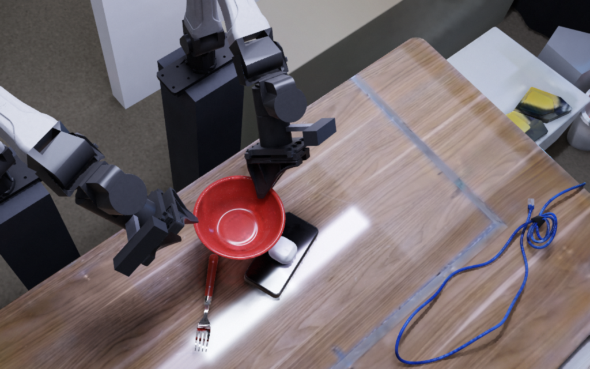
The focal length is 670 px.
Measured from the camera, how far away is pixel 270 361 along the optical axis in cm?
121.7

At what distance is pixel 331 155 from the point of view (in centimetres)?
143.1

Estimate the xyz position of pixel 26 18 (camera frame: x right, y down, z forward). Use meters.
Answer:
(-1.040, -0.642, 2.592)

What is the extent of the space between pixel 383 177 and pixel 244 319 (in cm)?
42.5

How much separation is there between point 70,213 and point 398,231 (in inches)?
51.28

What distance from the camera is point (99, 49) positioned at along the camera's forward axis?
2.560m

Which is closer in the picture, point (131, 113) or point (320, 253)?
point (320, 253)

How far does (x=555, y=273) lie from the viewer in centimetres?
135.7

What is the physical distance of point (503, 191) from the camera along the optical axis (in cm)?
143.5

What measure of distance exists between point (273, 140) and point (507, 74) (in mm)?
1480

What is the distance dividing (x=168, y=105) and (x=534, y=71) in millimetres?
1399

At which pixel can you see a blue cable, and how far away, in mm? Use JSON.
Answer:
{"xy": [543, 218], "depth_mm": 1369}

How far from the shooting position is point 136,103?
2.466m

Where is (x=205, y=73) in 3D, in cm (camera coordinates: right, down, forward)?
(-19.7, -24.5, 147.7)

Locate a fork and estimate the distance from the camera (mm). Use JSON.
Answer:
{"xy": [205, 321], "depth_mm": 1236}

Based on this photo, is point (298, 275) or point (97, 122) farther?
point (97, 122)

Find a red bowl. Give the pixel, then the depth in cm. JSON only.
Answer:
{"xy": [247, 233], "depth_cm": 122.3}

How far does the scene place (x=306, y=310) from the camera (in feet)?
4.161

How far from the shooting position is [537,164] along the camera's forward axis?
4.840 ft

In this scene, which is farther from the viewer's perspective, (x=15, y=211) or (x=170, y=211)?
(x=15, y=211)
